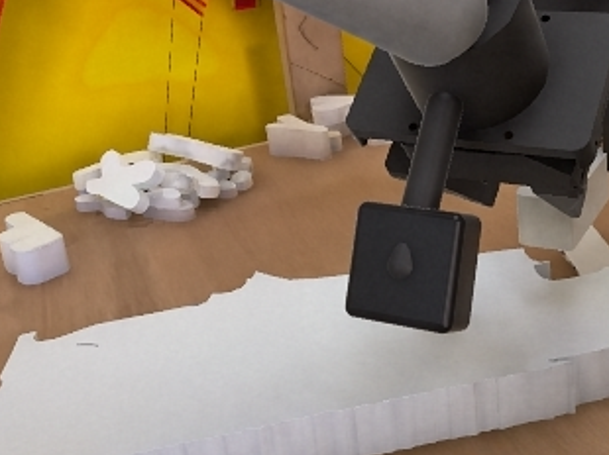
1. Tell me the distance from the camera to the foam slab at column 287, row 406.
Approximately 444 mm
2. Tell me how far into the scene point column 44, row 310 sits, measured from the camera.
Approximately 614 mm
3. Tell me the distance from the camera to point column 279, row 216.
Approximately 692 mm
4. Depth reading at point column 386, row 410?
Approximately 439 mm
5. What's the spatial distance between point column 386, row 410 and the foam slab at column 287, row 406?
Approximately 42 mm
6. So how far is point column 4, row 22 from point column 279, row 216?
Approximately 287 mm
